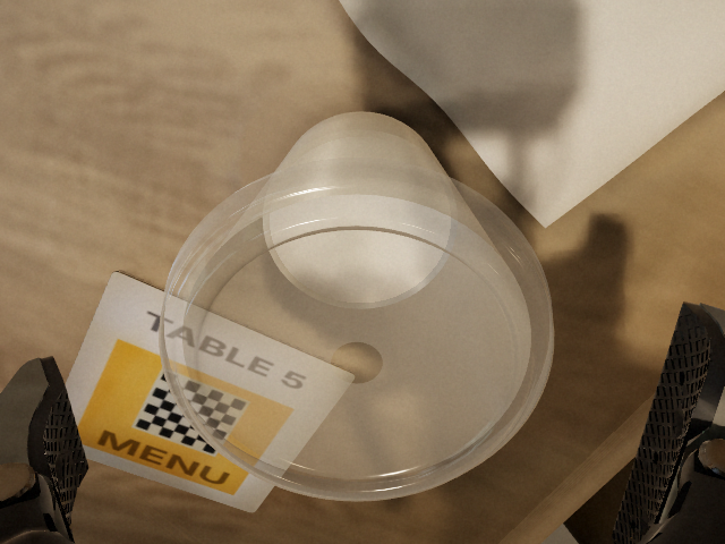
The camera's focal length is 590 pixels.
Find which of pixel (455, 481) and pixel (536, 10) lies farther from the camera.
A: pixel (455, 481)
B: pixel (536, 10)
Answer: A
Length of the straight line joining pixel (450, 87) and pixel (377, 59)?
A: 8.0 cm
B: 1.6 cm
C: 4.7 cm
D: 2.7 cm
Answer: D
How far away from the viewer does pixel (189, 69) sit?
A: 39.7 cm
B: 20.9 cm
Answer: B
please estimate depth for pixel (372, 101)
A: 21.5 cm
B: 10.5 cm
C: 5.2 cm
Answer: A
What's the distance from my viewpoint to pixel (450, 87)?
A: 10.6 cm
B: 20.9 cm
C: 5.4 cm
Answer: B
Estimate the distance from the camera to pixel (585, 255).
A: 50.4 cm
B: 24.5 cm
Answer: B
Say the depth of pixel (377, 59).
A: 20.8 cm
B: 40.3 cm
Answer: A
